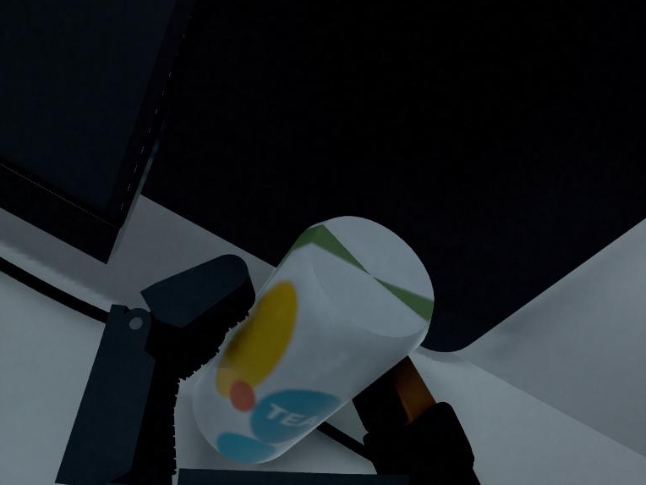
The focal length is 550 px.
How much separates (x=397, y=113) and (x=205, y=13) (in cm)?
14.3

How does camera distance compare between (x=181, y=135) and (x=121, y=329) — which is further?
(x=181, y=135)

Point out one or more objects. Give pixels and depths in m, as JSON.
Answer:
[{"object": "small colourful can", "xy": [300, 333], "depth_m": 0.168}]

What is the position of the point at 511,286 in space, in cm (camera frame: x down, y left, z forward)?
(2.4, -10.5, 30.5)

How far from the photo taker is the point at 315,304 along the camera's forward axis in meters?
0.162

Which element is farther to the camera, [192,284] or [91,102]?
[192,284]

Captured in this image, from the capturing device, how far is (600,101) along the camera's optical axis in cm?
22.7

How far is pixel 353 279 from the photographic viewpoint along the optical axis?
172 millimetres

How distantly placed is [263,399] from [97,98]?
11.4cm

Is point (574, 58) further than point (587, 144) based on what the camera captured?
No

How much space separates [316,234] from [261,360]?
48mm

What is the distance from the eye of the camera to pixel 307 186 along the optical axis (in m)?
0.290

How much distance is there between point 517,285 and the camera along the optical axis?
30.3 centimetres

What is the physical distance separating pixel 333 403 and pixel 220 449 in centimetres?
6.8

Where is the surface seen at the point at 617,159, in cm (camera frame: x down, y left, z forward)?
(-3.7, -13.0, 24.2)

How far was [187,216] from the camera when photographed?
323mm

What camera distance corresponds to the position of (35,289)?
0.884 ft

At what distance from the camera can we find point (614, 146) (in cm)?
23.9
